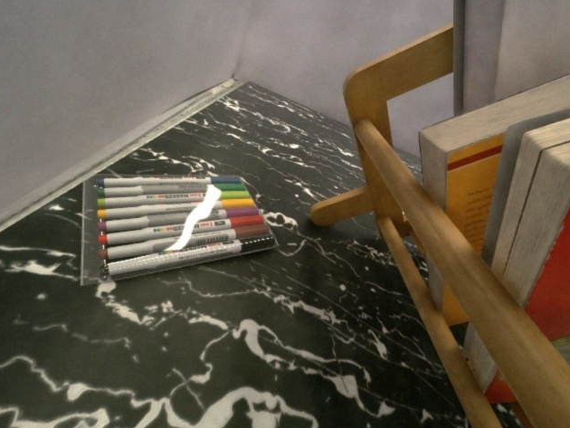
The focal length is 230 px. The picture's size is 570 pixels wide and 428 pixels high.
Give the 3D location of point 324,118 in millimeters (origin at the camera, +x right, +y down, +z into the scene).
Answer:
(112, -270, 652)

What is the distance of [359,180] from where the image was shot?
16.71 inches

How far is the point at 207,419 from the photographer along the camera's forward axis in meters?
0.12

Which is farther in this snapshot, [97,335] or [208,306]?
[208,306]

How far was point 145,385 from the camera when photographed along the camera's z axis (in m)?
0.12

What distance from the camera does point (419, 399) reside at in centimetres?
16.9

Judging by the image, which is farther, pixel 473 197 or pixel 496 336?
pixel 473 197

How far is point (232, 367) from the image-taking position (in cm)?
14.2

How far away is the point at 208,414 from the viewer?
4.82 inches

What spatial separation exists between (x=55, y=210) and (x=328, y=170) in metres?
0.35

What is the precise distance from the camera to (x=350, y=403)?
0.15 m

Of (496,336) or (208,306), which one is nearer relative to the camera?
(496,336)

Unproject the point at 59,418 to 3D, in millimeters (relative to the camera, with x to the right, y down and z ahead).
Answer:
(-103, 93, 104)

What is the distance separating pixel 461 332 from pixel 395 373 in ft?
0.37

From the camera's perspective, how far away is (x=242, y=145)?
0.36m

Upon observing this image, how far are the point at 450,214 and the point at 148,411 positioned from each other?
0.18 metres

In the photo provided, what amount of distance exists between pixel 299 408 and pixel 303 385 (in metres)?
0.01
